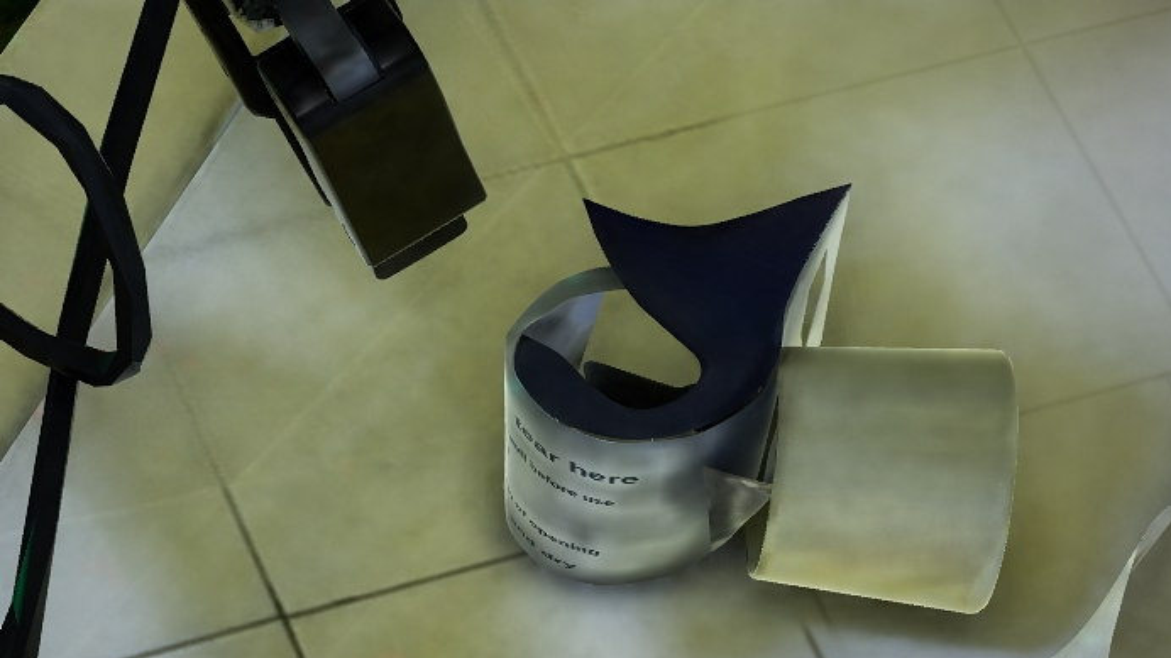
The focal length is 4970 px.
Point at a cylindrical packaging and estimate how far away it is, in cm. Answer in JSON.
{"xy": [586, 486], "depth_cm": 107.9}
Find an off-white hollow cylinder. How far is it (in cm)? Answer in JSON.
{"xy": [941, 469], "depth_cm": 106.9}
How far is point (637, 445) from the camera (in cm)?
106.6
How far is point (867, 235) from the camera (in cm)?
118.0
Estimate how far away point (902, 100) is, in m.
1.209
